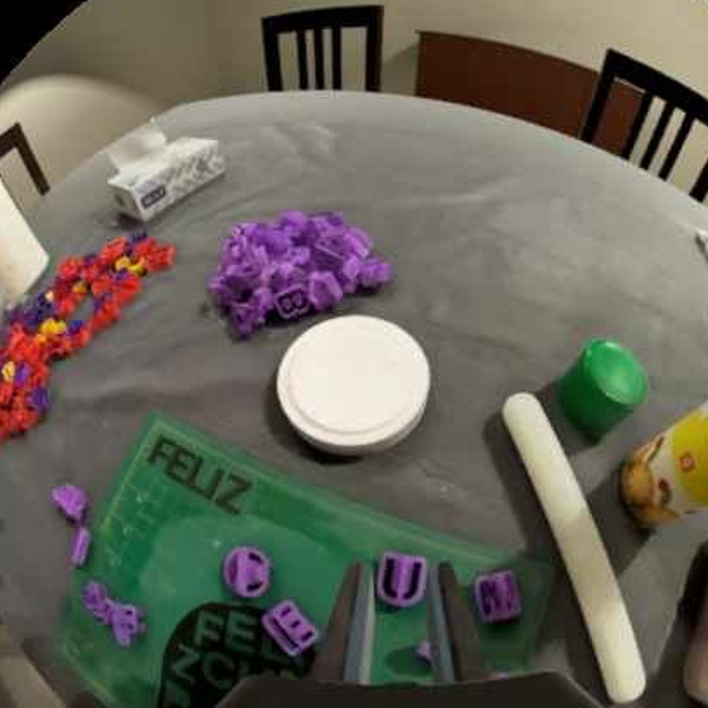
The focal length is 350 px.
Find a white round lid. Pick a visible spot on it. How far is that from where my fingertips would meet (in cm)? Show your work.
Where the fingertips would meet: at (400, 592), depth: about 9.5 cm
White round lid: at (383, 383), depth: about 22.2 cm
Ahead = object depth - fingertip depth = 22.2 - 9.5 = 12.7 cm
Right of the fingertips: about -1.0 cm
Down from the fingertips: about -6.9 cm
Straight-line distance = sqrt(ahead^2 + right^2 + down^2) = sqrt(12.7^2 + (-1.0)^2 + (-6.9)^2) = 14.5 cm
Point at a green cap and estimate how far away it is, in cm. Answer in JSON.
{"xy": [622, 386], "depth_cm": 20.0}
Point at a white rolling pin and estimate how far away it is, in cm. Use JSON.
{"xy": [603, 630], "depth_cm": 14.8}
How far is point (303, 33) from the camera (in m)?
0.575
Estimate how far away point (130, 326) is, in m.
0.261
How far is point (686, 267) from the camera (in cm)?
36.1
